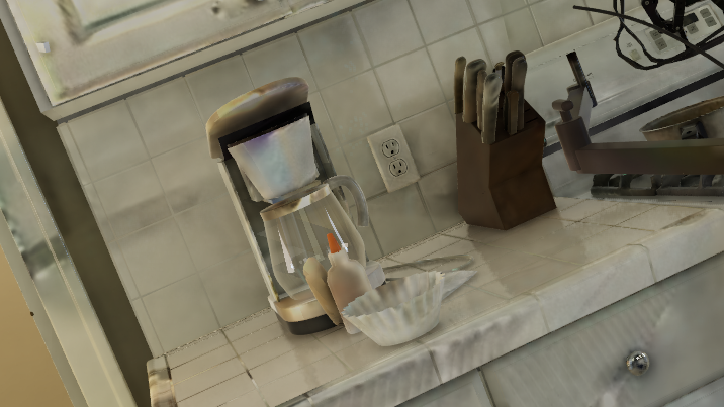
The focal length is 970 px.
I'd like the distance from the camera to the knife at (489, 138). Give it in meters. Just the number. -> 1.54
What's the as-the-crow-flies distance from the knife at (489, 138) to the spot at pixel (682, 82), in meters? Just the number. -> 0.47
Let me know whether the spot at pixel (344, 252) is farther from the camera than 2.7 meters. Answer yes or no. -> No.
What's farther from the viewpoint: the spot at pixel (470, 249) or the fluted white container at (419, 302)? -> spot at pixel (470, 249)
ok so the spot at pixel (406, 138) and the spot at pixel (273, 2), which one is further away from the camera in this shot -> spot at pixel (406, 138)
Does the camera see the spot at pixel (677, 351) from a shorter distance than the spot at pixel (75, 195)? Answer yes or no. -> Yes.
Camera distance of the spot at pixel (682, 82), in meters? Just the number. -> 1.79
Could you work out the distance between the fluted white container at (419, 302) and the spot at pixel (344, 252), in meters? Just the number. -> 0.18
